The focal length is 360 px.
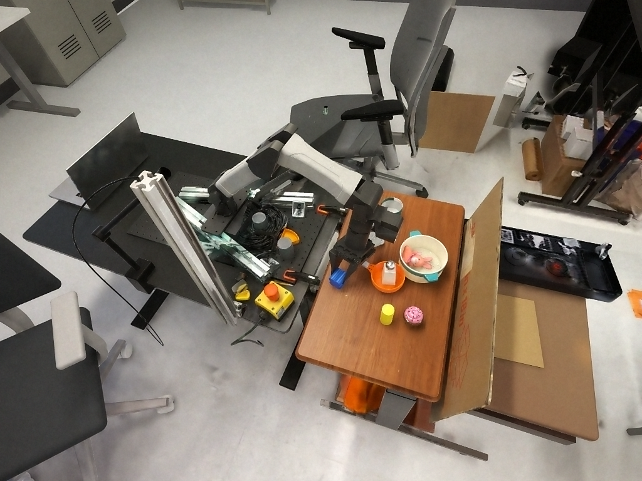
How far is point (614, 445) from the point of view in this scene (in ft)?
4.523

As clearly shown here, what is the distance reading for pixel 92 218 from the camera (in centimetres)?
126.0

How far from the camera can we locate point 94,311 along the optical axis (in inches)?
72.03

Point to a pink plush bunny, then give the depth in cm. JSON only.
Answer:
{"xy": [407, 257], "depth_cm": 100.0}

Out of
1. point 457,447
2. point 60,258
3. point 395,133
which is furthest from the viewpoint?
point 60,258

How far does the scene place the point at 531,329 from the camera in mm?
1018

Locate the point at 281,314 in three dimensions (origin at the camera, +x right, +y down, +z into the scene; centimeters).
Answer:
(-10.6, 19.8, 97.1)

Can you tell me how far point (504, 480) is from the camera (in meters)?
1.333

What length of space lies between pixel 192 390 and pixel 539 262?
4.693ft

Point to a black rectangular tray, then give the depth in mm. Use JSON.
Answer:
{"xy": [525, 266], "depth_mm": 1082}

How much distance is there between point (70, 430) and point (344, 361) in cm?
85.4

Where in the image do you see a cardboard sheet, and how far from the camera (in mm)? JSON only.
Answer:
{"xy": [491, 322], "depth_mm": 750}

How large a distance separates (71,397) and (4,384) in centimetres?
23.7

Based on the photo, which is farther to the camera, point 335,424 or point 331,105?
point 331,105

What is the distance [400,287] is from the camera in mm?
954

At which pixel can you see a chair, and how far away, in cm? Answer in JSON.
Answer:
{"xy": [353, 132], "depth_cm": 176.8}

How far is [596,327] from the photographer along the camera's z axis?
1.650m

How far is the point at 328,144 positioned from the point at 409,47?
21.89 inches

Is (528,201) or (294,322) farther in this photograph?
(528,201)

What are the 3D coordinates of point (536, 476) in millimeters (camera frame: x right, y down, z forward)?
(790, 866, 1335)

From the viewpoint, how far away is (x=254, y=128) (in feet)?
8.660

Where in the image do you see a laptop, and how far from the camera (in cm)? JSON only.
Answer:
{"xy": [118, 153], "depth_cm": 127.0}
